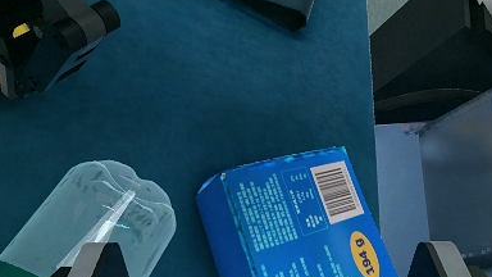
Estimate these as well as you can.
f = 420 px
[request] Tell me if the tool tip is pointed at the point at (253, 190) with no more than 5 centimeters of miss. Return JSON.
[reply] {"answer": false}
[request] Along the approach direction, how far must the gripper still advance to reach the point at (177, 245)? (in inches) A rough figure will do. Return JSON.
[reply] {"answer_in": 4}
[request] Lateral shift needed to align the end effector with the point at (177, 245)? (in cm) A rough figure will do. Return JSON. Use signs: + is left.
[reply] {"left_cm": 5}
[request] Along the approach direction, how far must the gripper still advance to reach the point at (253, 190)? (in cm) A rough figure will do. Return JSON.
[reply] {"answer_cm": 11}
